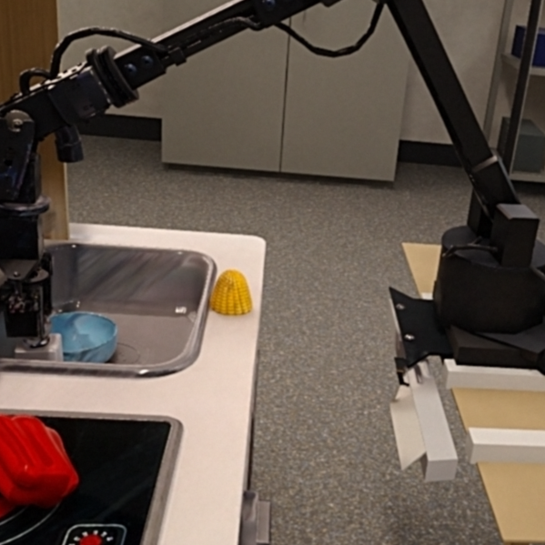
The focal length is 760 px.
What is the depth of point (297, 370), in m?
1.706
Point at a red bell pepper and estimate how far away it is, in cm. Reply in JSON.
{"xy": [27, 449], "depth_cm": 44.2}
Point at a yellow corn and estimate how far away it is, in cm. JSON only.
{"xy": [226, 296], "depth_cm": 71.5}
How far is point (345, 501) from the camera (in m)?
1.327
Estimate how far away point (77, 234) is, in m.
0.860
